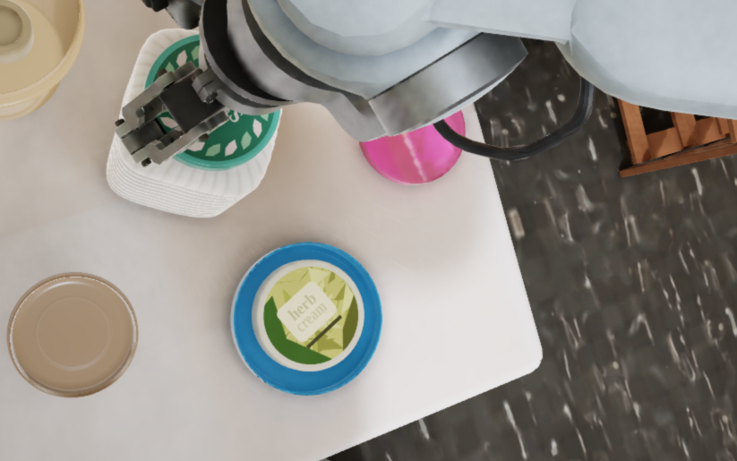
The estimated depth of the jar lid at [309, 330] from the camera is 79 cm.
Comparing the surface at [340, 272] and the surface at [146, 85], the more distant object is the surface at [340, 272].
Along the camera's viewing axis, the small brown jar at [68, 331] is 75 cm out.
